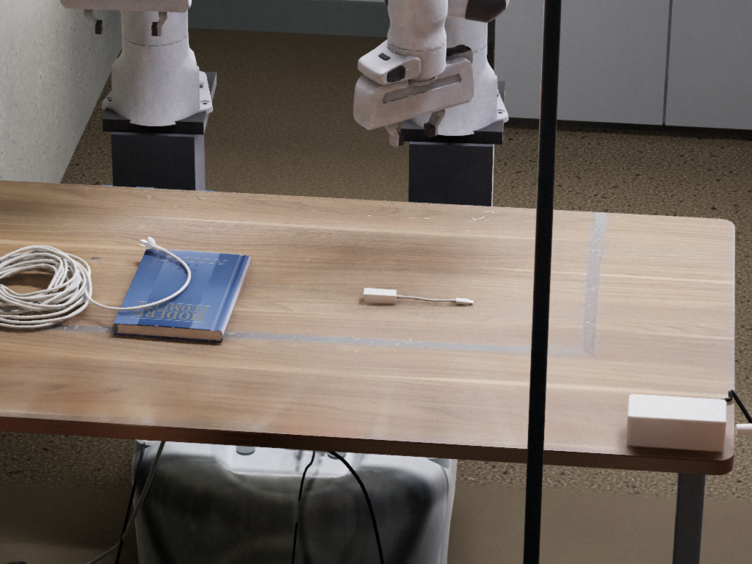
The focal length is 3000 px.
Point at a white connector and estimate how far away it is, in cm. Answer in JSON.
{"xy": [386, 294], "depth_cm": 449.8}
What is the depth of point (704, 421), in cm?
412.0
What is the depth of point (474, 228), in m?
4.725
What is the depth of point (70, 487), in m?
5.638
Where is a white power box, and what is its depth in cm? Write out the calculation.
Location: (674, 425)
Opposite edges: (627, 419), (726, 426)
Size in the image = √((726 − 627)² + (426 − 419)²) = 99 px
Real size ≈ 13.6 cm
Distance from the camera = focal length × real size / size in the image = 3000 × 13.6 / 99 = 412.1 cm
